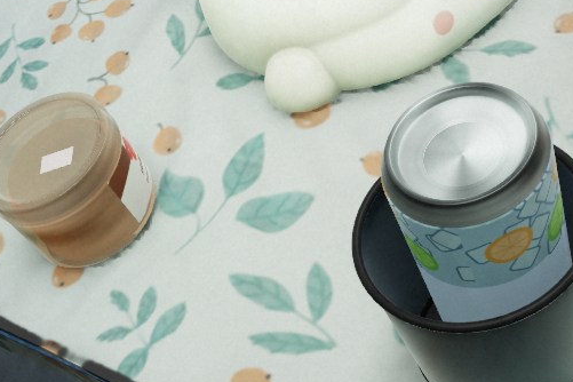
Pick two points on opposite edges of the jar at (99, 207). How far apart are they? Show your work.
Physical span ≈ 8.0 cm
Edge pixels: (43, 255), (147, 168)
Span in the image = √((147 - 43)² + (255 - 168)²) = 136 px
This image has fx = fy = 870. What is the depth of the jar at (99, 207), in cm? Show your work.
Distance from the camera = focal length · physical span / span in the image = 870 · 8.0 / 136 = 51.2 cm
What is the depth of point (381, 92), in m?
0.510
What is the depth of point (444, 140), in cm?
29.7
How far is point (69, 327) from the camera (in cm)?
50.3
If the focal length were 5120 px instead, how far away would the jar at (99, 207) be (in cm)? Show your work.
Distance from the camera = focal length · physical span / span in the image = 5120 · 8.0 / 136 = 301.2 cm
